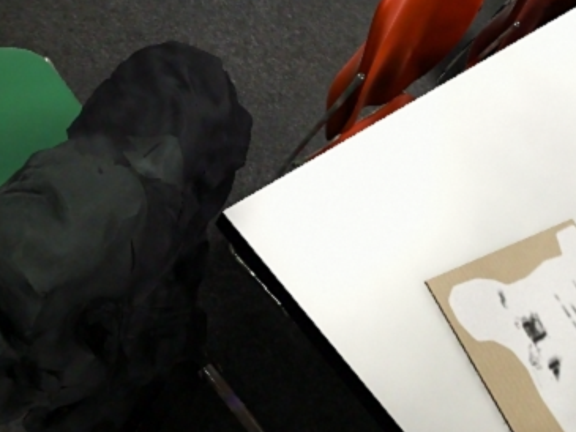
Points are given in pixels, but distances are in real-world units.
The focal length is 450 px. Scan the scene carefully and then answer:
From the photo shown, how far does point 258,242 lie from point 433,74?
194.7cm

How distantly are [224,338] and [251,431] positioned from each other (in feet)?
0.864

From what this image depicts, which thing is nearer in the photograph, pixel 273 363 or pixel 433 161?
pixel 433 161

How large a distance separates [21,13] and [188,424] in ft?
4.293

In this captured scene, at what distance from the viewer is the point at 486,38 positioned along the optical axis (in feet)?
3.577

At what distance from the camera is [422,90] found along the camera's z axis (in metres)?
2.001

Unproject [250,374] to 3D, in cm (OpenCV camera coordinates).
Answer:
(-9.4, 39.0, 107.9)

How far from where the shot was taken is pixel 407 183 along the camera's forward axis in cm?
52.5

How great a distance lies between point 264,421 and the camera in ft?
3.401

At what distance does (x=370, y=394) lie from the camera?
1.238 feet

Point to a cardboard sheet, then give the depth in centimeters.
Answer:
[548, 327], 49.3 centimeters

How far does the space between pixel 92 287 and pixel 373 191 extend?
12.01 inches

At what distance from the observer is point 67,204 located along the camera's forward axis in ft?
0.978

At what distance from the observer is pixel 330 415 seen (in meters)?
1.109

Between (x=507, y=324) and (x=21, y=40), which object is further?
(x=21, y=40)

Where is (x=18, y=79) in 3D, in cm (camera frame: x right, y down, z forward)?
(-44.3, -22.4, 71.2)

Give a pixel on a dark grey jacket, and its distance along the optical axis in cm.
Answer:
(175, 70), 43.0 cm

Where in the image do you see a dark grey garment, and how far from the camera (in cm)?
[38,342], 36.2 cm

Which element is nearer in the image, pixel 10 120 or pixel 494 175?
pixel 494 175

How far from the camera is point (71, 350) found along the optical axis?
456mm
